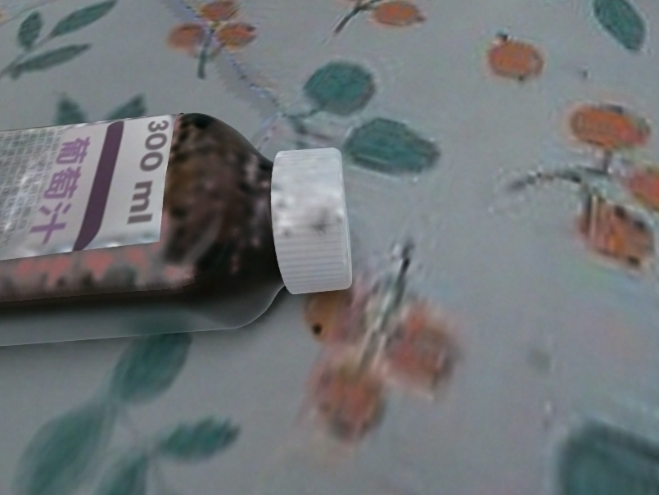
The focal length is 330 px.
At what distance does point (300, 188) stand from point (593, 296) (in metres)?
0.10

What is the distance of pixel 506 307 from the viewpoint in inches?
3.97

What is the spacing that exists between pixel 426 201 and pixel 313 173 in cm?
5.8

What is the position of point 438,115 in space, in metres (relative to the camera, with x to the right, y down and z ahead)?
(0.046, -0.055, 0.131)

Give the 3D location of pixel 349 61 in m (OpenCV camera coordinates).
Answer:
(0.010, -0.087, 0.148)

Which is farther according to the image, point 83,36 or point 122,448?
point 83,36

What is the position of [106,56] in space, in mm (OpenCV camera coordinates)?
(-111, -96, 166)

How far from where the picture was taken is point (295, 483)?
91 millimetres

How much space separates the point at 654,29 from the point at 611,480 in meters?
0.18

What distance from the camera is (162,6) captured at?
0.18 metres

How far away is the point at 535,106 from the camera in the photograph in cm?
12.8

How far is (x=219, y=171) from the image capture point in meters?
0.07

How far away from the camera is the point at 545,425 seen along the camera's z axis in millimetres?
89

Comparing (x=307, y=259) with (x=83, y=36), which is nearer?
(x=307, y=259)

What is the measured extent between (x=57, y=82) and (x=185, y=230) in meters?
0.16

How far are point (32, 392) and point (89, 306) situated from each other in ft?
0.21

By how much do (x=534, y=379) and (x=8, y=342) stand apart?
15.0cm

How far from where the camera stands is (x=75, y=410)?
0.10 metres

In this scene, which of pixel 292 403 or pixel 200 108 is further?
pixel 200 108

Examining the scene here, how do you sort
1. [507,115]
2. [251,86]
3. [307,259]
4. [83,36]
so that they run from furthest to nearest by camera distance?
[83,36], [251,86], [507,115], [307,259]

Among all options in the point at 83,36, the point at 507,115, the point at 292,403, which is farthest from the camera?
the point at 83,36

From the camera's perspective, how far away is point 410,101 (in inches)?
5.34

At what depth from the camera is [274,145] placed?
5.29 inches
